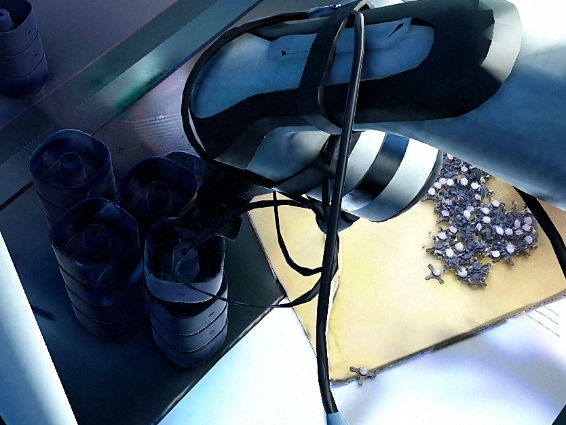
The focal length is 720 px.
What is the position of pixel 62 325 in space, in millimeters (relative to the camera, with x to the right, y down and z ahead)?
(-271, 139, 895)

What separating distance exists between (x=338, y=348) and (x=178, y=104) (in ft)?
1.557

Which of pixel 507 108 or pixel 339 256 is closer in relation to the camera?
pixel 507 108

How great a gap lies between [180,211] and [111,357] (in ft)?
0.697

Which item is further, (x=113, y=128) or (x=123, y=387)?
(x=113, y=128)

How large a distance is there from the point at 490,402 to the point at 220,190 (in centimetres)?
43.6

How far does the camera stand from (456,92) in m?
0.307

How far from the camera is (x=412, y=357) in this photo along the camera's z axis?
2.920 feet

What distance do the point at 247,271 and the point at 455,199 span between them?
315mm

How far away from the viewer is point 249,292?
94.1 centimetres

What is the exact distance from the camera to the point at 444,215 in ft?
3.318

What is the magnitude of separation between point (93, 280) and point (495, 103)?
1.851 feet

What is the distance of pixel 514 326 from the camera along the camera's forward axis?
0.927 meters

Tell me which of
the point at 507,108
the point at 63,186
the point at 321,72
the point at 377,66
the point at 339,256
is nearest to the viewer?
the point at 507,108

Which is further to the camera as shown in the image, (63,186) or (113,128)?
(113,128)

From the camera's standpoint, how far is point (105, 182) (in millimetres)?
848

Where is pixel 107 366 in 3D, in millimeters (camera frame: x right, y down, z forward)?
(-210, 184, 868)

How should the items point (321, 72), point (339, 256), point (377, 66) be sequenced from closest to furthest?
point (377, 66)
point (321, 72)
point (339, 256)

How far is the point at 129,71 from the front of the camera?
1.151m

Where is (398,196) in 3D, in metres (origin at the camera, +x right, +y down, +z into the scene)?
(0.079, -0.011, 0.491)

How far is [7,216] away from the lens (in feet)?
3.226

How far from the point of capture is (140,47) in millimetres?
1190

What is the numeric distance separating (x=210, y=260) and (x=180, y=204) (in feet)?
0.323
